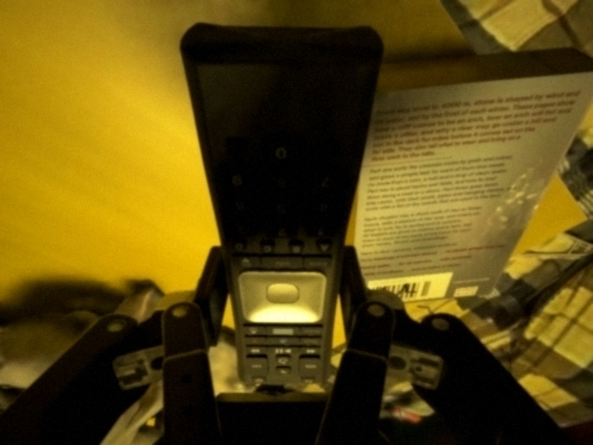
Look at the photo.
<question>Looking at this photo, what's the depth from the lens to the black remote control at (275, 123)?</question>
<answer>10.0 cm.</answer>
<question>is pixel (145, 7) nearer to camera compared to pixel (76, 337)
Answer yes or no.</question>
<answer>Yes.</answer>
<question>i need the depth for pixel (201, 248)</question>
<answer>27.4 cm.</answer>
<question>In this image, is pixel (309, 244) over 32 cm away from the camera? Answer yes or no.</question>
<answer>No.</answer>
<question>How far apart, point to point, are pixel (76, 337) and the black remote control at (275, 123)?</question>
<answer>24.5 cm.</answer>
